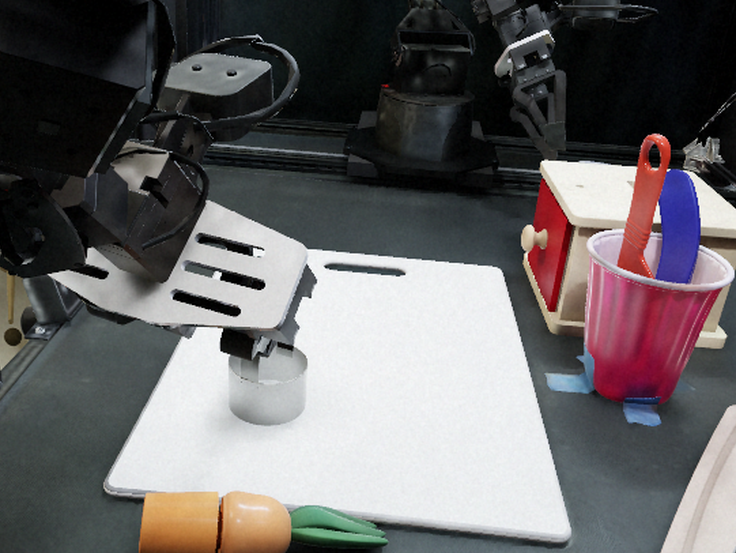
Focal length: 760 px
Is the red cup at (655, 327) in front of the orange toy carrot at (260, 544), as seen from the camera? no
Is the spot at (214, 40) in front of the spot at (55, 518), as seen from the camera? no
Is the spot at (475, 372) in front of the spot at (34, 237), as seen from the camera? no
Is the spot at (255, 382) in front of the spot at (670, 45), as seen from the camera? yes
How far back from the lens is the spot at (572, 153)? 115.7 centimeters
